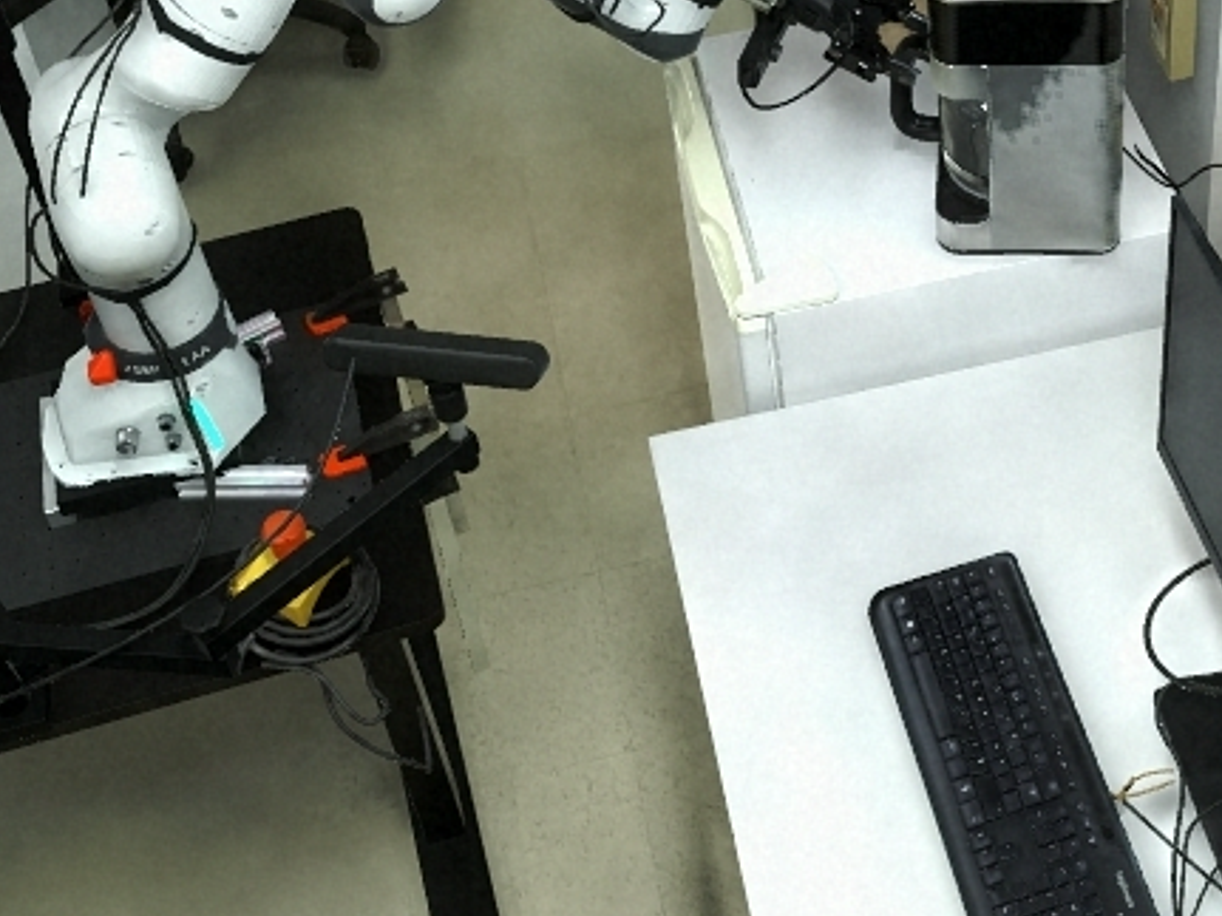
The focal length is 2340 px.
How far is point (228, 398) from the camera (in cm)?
231.2
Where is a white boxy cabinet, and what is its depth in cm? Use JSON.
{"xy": [741, 344], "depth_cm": 253.4}
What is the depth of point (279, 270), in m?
2.583
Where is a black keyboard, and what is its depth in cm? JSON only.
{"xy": [1044, 772], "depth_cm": 219.7}
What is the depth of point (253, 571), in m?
2.199
